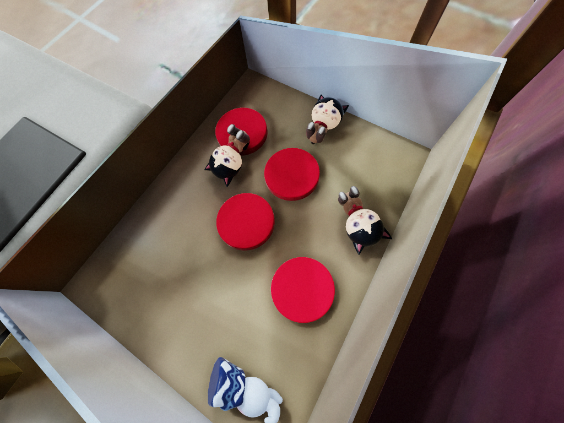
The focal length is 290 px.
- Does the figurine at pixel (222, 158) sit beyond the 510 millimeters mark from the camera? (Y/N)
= N.
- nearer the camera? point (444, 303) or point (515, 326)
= point (515, 326)
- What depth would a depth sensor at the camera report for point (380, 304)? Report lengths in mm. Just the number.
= 151
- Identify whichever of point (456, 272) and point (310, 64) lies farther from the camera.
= point (456, 272)
